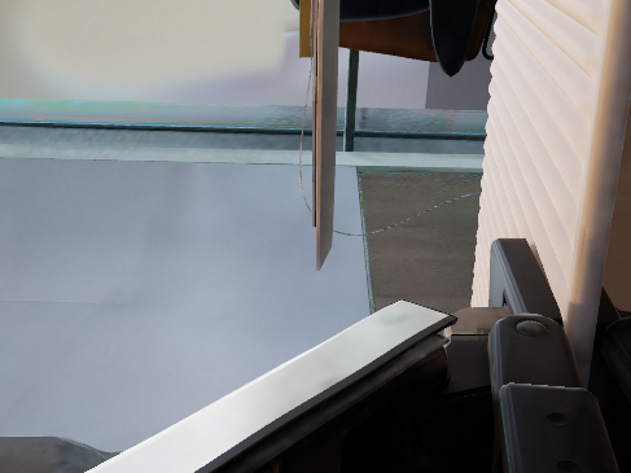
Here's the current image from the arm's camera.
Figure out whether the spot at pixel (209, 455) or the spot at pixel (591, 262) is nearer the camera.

The spot at pixel (209, 455)

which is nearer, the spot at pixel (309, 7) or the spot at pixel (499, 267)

The spot at pixel (499, 267)

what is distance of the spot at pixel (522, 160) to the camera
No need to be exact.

7 in

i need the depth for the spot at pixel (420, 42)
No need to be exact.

76 in

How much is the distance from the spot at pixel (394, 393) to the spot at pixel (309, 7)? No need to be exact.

45 in

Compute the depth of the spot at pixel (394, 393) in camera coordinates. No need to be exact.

4 in

